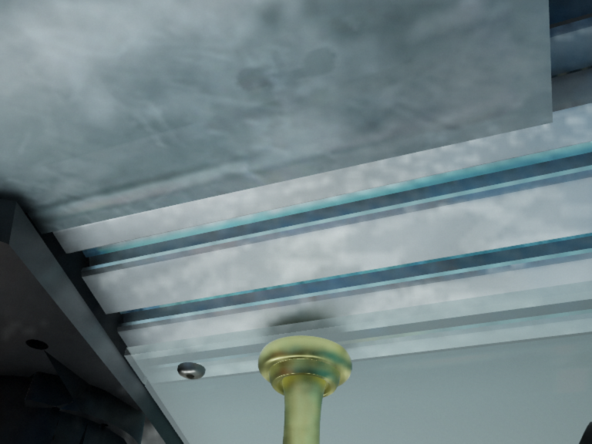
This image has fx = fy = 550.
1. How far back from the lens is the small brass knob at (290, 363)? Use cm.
16.2 centimeters.
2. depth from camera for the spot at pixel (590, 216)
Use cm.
12.4 centimeters.
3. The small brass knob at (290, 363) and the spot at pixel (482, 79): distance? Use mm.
101 millimeters.
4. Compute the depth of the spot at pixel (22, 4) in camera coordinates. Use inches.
3.5 inches.
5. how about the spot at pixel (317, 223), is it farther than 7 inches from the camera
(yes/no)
No.
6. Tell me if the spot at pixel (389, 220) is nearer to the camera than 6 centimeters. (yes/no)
No.
